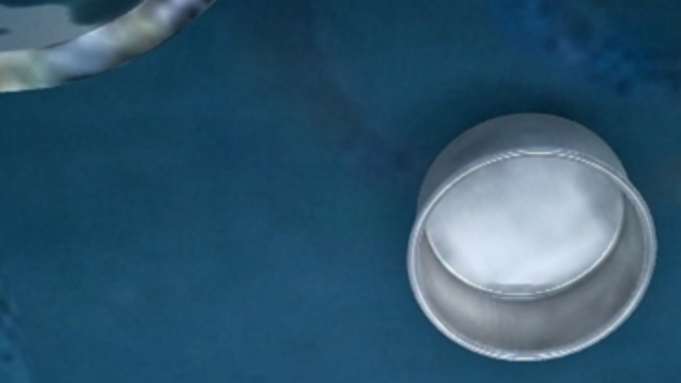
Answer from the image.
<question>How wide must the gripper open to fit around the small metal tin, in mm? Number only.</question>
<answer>50</answer>
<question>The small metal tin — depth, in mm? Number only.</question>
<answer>254</answer>
